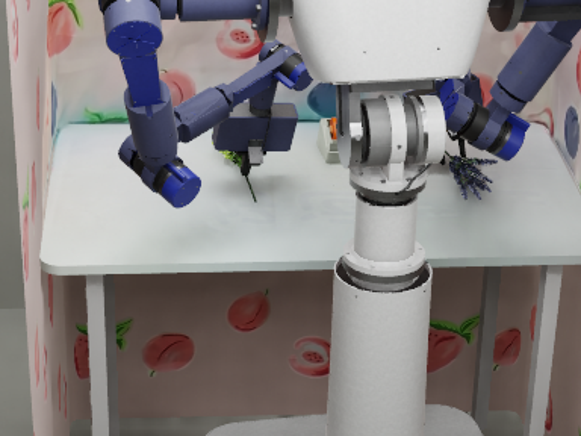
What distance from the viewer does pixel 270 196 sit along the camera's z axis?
2963mm

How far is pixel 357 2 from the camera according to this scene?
2314mm

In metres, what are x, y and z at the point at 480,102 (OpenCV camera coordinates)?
(0.371, -0.226, 3.032)

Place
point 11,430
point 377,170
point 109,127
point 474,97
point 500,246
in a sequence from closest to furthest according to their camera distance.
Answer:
1. point 377,170
2. point 500,246
3. point 474,97
4. point 109,127
5. point 11,430

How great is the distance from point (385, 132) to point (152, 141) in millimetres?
377

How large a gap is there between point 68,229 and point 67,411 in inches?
30.12

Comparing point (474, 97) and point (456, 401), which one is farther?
point (456, 401)

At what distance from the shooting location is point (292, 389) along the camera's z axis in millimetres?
3587

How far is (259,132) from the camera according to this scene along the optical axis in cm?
292.6

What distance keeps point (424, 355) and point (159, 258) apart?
500mm

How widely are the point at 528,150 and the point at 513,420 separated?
751 mm

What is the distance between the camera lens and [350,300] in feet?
8.256

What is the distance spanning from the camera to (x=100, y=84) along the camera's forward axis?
10.516ft

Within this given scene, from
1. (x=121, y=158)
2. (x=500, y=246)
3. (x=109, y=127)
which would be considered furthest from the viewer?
(x=109, y=127)

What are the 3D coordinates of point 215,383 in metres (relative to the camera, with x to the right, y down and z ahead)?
(-0.172, 0.380, 3.566)

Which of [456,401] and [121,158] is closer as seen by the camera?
[121,158]

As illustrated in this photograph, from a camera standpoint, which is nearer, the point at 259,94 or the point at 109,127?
the point at 259,94

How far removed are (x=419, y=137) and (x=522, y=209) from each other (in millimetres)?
593

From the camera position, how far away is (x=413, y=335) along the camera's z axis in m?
2.541

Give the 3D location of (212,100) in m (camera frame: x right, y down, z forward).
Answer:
(-0.135, -0.203, 2.691)

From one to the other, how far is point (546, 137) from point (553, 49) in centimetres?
68.2

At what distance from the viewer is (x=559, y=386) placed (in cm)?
328.3

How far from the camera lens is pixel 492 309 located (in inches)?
135.27
